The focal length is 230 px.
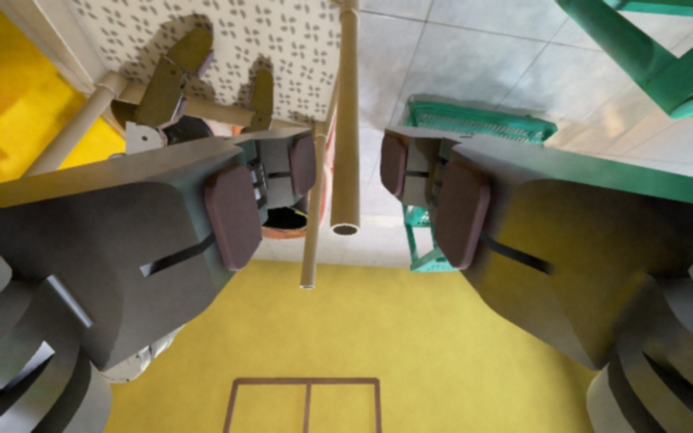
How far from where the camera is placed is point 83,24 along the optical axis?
27.1 cm

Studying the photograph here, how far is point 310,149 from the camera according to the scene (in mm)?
126

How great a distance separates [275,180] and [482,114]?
102.0 centimetres

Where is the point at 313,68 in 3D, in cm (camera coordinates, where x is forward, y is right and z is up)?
(31.2, -4.5, 20.2)

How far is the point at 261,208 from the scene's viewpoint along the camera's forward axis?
0.326ft

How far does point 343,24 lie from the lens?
223 millimetres

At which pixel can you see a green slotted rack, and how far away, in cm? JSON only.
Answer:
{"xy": [509, 121], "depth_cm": 88.9}

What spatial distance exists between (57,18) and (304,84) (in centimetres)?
26.9

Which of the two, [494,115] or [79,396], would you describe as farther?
[494,115]

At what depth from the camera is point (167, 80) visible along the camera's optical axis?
253 millimetres

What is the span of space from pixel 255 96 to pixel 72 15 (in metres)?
0.212

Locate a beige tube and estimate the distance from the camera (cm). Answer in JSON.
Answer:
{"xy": [348, 102], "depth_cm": 16.4}

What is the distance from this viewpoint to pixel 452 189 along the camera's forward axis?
0.068 meters

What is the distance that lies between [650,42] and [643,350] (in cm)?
45.4

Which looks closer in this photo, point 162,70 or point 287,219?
point 162,70

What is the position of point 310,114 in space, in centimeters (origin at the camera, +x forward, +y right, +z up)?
(37.5, -6.0, 16.9)

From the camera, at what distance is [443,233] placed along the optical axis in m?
0.074

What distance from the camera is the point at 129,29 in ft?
0.904

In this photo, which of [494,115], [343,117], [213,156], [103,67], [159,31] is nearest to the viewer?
[213,156]
